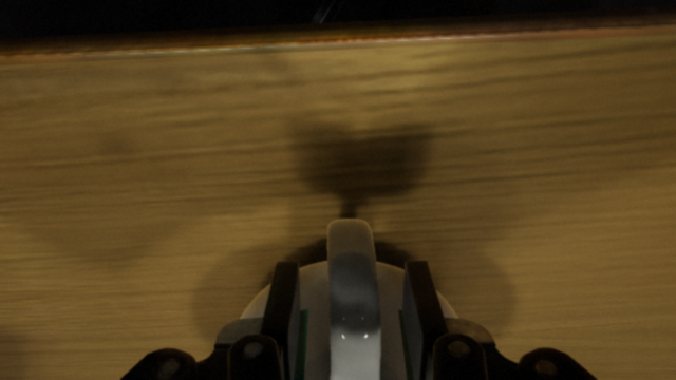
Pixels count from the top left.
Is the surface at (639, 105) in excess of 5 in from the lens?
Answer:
Yes.
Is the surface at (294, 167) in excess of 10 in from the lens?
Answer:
No.
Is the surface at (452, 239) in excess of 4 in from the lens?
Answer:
Yes.
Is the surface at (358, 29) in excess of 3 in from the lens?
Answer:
Yes.
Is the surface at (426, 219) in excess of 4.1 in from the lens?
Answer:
Yes.
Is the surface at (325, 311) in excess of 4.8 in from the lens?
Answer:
Yes.
